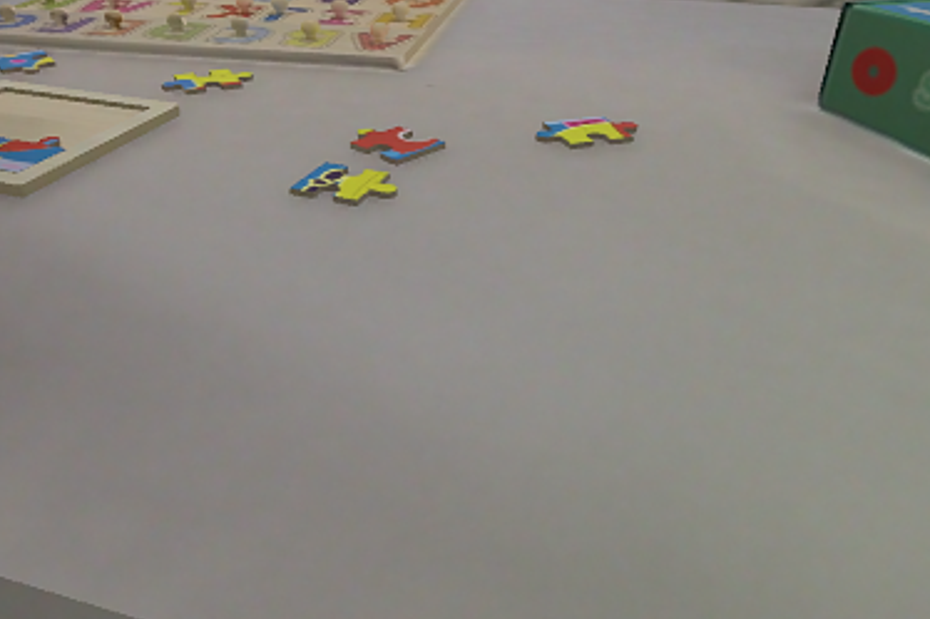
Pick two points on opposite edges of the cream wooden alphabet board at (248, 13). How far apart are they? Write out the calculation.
Physical size ≈ 28.6 cm
Opposite edges: (20, 4), (444, 21)
Apparent size = √((444 - 20)² + (21 - 4)²) = 424 px
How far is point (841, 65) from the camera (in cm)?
41.2
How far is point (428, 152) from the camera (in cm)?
38.1
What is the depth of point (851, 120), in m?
0.409
